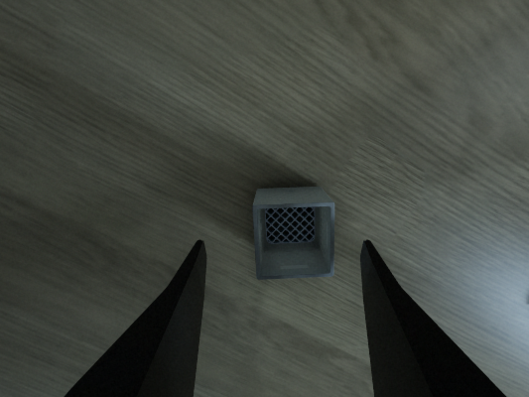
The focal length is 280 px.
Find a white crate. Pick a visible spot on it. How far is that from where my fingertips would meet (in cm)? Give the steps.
Where the fingertips would meet: at (283, 250), depth ≈ 13.3 cm
White crate: at (270, 254), depth ≈ 16.4 cm
Forward = object depth - fingertip depth = 16.4 - 13.3 = 3.1 cm
Right of the fingertips ≈ -0.7 cm
Down from the fingertips ≈ 0.9 cm
Total distance = sqrt(forward^2 + right^2 + down^2) = sqrt(3.1^2 + (-0.7)^2 + 0.9^2) = 3.3 cm
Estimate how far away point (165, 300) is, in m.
0.101
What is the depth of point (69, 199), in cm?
16.7
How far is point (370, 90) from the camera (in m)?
0.158
